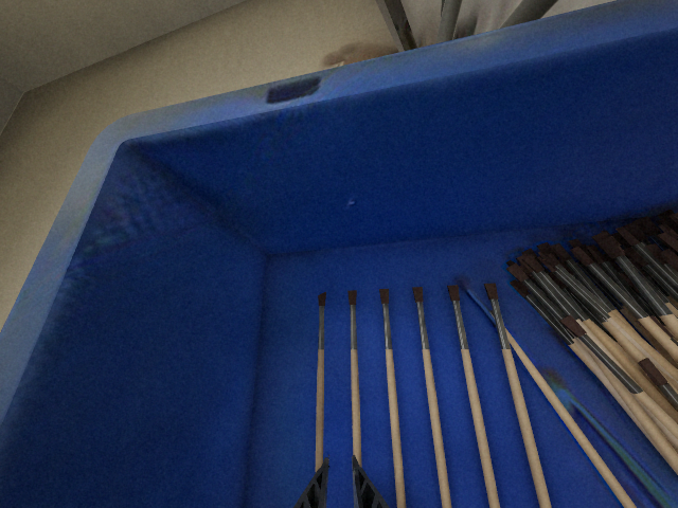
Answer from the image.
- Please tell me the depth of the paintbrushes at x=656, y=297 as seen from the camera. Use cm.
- It's 11.7 cm away.
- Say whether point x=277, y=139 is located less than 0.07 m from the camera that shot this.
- Nope
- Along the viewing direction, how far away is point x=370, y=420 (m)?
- 0.144 m.
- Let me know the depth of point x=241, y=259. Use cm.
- Maybe 16.6 cm.
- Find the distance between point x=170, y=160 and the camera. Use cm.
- Approximately 10.7 cm.
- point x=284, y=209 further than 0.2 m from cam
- Nope
